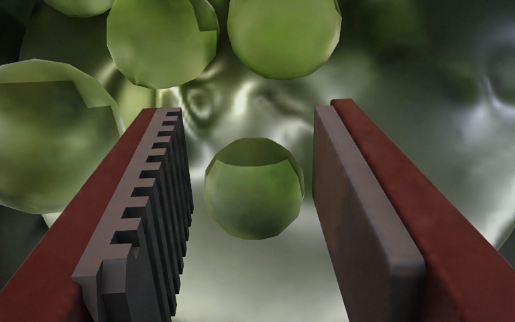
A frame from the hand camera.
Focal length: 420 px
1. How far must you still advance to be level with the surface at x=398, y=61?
2.1 centimetres
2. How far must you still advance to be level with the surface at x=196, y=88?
2.0 centimetres
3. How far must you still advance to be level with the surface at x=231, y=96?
1.8 centimetres
